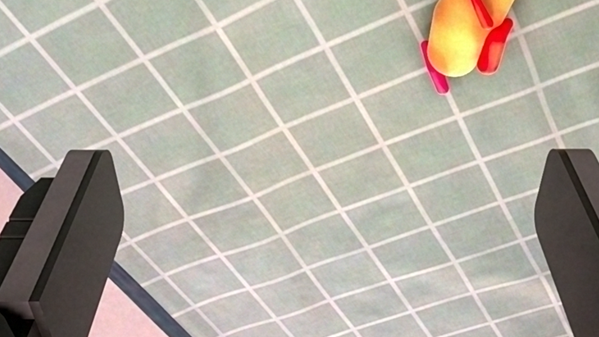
How far ahead, along the approach direction, is pixel column 253, row 276 from the gripper fingers? Report lengths in m. Format: JSON
Answer:
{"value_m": 0.201}
Would the gripper have to move left or right to meet pixel column 253, row 276? Format: JSON
Answer:
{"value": "left"}
